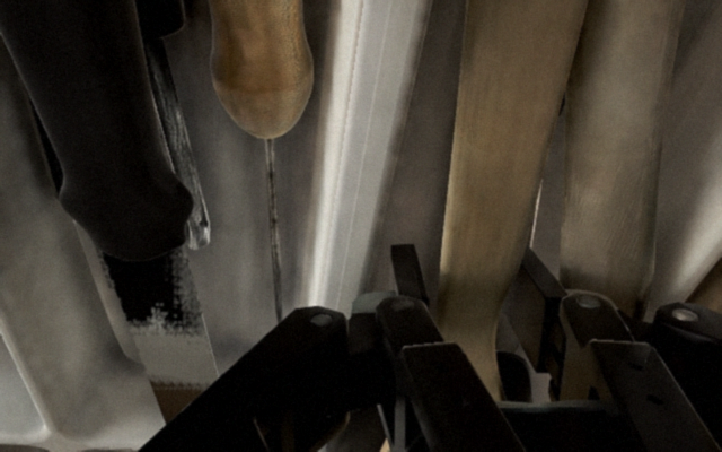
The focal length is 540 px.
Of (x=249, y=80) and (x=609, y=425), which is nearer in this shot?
(x=609, y=425)

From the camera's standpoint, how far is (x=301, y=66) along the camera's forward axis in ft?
0.434

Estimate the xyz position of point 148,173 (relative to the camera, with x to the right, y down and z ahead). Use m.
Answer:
(-0.050, -0.012, 0.127)

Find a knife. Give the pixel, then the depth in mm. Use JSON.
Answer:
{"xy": [104, 51], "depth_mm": 108}

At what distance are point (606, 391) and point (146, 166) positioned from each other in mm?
106

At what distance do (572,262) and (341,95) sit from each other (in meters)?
0.081

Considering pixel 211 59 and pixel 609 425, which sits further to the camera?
pixel 211 59

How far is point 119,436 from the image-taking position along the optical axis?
0.680 feet

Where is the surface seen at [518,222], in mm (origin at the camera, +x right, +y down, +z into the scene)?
(40, -1, 137)

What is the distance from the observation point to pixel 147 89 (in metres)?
0.120

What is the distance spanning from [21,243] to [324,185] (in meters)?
0.088

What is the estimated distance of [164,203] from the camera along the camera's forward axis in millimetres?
133

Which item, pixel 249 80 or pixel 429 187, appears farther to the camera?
pixel 429 187

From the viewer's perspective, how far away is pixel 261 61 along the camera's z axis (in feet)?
0.411

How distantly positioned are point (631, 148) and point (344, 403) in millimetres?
89

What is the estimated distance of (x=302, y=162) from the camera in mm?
175

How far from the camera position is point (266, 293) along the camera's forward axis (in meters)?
0.217

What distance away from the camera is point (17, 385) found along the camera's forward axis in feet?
0.703
